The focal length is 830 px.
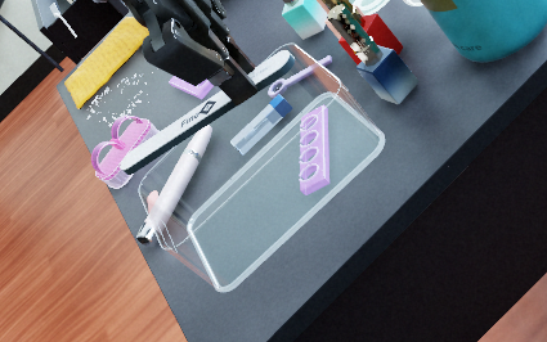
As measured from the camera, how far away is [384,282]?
2.023 feet

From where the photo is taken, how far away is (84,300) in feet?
7.718

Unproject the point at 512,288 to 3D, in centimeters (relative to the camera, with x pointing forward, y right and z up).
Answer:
(66.8, 19.0, -9.4)

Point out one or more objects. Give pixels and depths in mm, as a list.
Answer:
- blue nail polish bottle (395,84): 650 mm
- yellow cloth (122,43): 1166 mm
- white nail file (213,106): 641 mm

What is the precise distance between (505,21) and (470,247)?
0.561 ft

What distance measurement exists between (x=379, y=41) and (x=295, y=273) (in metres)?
0.211

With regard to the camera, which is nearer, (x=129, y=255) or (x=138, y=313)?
(x=138, y=313)

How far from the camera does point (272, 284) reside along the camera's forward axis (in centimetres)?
61.7

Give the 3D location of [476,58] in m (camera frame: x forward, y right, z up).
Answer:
(0.618, 0.150, 0.083)

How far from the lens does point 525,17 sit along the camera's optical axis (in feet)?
1.931

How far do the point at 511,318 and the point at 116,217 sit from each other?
1.458m

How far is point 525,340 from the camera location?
4.441ft

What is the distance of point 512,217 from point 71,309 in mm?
1924

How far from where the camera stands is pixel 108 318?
2.205m

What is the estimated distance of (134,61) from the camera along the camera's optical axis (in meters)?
1.111

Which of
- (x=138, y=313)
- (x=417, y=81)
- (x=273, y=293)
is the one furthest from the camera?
(x=138, y=313)

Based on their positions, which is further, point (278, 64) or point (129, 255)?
point (129, 255)

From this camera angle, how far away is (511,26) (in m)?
0.589
